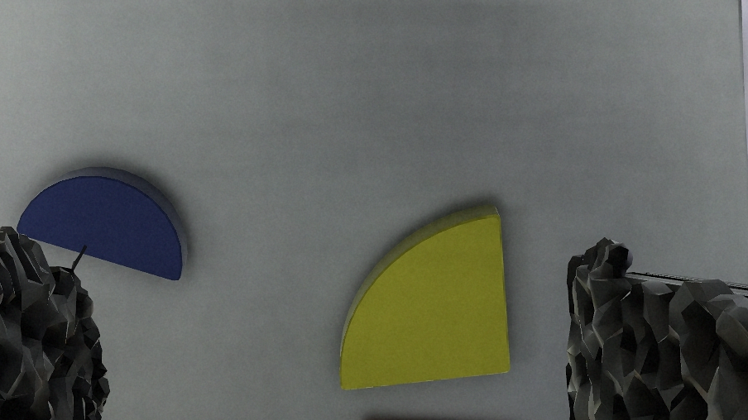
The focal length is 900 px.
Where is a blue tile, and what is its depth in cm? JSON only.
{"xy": [110, 206], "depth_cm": 12.5}
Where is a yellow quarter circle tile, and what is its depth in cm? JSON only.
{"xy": [419, 296], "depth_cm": 13.1}
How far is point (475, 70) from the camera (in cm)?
12.3
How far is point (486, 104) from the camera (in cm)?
12.5
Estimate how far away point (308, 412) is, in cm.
14.3
